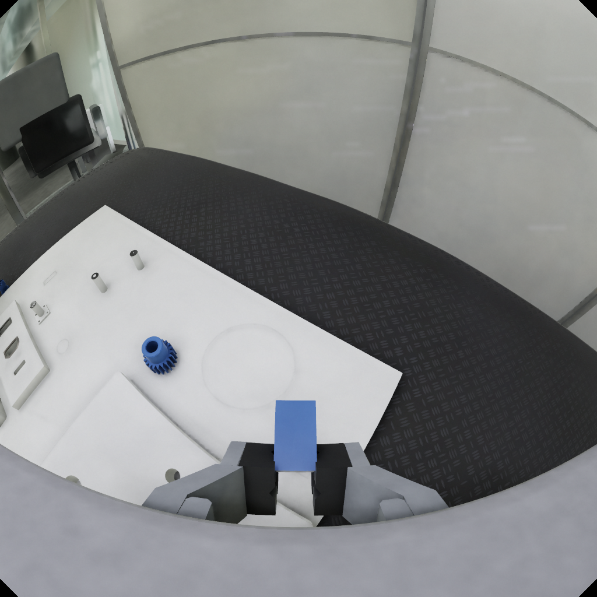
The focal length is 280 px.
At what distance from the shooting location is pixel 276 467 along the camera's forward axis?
0.217 feet

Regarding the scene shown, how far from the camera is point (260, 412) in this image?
0.160 meters

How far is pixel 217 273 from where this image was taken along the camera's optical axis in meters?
0.225

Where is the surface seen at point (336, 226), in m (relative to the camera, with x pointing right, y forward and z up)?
(0.039, 0.279, 0.073)

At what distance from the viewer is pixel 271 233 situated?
26.8cm

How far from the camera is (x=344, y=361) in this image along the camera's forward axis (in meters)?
0.183

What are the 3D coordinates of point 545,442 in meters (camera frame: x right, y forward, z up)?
(0.198, 0.143, -0.116)

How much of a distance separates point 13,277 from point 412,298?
45.8cm

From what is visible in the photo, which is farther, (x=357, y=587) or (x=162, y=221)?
(x=162, y=221)

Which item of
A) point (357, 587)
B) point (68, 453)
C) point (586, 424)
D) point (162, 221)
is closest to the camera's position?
point (357, 587)

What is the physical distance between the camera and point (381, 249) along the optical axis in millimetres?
261

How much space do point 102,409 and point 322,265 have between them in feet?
0.671

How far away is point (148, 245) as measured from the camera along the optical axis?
24.5 centimetres

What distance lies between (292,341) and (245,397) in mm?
50

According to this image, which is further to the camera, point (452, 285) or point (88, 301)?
point (452, 285)

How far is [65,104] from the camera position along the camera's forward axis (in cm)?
92.2

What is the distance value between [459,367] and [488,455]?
2.83 inches
